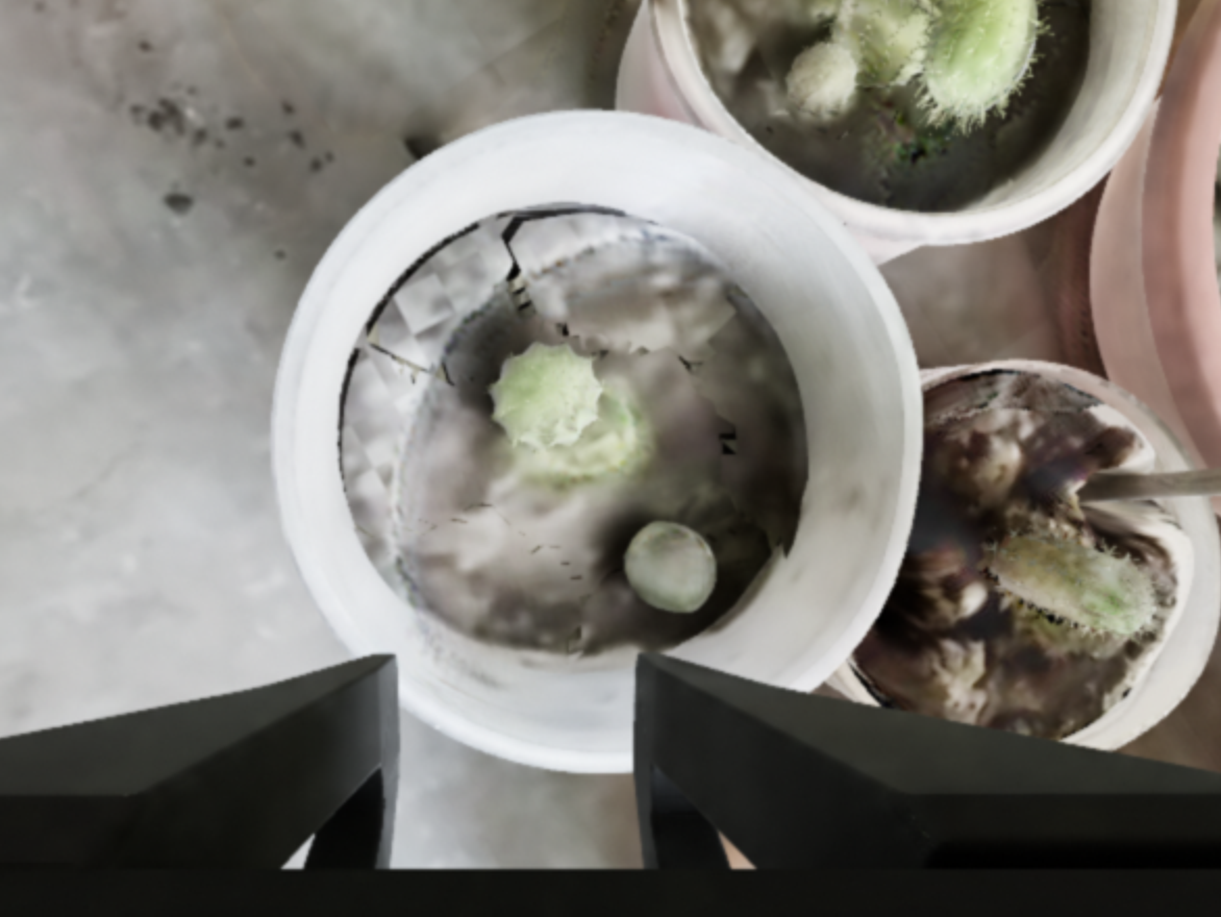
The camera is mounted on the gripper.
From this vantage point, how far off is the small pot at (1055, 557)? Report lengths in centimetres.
21.7 cm

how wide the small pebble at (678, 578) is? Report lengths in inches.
0.7 in

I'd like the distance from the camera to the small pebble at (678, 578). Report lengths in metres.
0.202 m

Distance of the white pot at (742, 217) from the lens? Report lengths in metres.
0.201 m

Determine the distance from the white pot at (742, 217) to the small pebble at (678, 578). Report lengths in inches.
2.7 in

